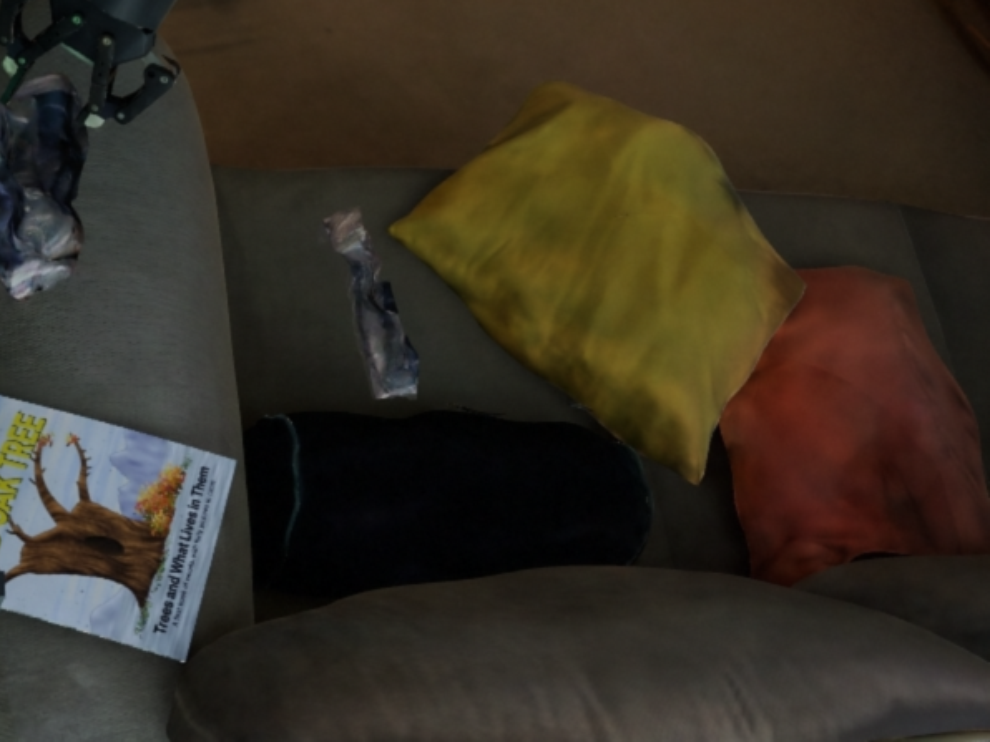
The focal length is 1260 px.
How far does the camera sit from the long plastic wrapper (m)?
About 1.32 meters
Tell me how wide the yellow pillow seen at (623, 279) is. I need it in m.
About 0.40 meters
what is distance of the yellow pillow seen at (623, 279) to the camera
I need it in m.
About 1.38 meters
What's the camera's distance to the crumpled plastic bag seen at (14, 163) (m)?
About 0.93 meters
